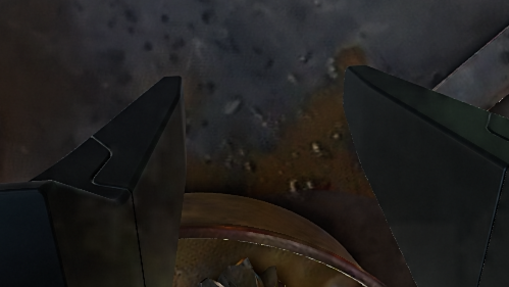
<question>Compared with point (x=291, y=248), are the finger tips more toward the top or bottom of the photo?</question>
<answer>The finger tips are closer to the top edge than point (x=291, y=248).</answer>
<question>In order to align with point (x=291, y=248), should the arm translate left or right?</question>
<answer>From what I can see, right.</answer>
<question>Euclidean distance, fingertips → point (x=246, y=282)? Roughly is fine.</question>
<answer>The fingertips are 0.16 m from point (x=246, y=282).</answer>
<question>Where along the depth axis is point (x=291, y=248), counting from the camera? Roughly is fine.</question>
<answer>0.18 m.</answer>
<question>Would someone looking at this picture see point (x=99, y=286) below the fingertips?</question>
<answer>Yes.</answer>
